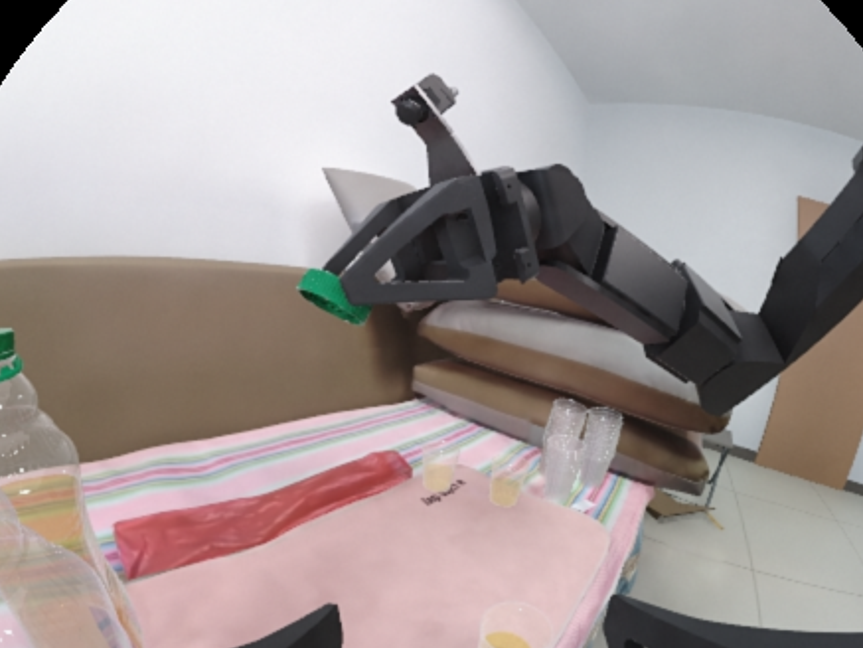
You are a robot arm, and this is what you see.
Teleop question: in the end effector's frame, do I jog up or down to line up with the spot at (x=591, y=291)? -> Up
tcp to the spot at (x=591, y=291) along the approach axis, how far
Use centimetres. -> Around 21.0 centimetres
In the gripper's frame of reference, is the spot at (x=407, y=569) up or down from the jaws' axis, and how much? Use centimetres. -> Down by 19.3 centimetres
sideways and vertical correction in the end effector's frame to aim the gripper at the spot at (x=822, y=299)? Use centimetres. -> Right by 35.4 centimetres, then up by 13.2 centimetres
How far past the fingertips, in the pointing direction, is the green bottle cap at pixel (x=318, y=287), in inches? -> Around 3.2 inches
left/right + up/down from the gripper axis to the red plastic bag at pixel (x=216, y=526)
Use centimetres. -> Left by 30.6 centimetres, then down by 14.8 centimetres
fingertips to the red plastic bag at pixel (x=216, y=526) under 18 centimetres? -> No
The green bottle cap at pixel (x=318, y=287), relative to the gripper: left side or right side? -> Left
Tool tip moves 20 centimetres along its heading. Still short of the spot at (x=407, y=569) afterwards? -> Yes
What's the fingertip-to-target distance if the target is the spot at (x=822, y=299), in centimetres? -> Around 40.1 centimetres
